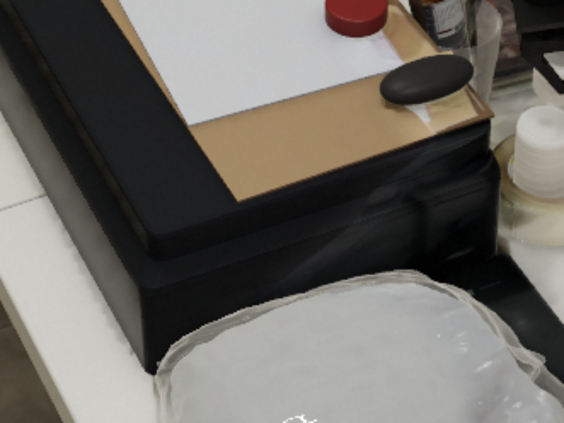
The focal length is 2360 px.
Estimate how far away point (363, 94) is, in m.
2.114
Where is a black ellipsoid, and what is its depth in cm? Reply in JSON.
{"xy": [406, 84], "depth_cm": 208.4}
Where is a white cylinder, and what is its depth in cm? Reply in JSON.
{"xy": [549, 140], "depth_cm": 213.5}
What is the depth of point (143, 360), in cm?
207.9
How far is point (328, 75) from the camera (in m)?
2.131
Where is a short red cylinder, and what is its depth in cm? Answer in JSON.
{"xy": [356, 9], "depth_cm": 216.6}
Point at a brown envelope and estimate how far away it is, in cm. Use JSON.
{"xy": [288, 152], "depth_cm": 206.2}
